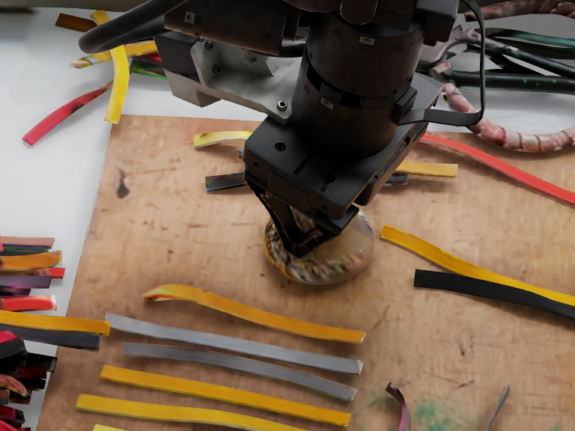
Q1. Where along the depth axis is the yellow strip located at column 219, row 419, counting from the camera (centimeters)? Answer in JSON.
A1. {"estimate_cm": 107.0}

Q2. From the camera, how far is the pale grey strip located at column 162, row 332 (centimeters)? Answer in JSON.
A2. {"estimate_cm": 111.3}

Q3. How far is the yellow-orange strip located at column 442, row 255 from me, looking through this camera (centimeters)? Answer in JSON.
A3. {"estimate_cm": 114.1}

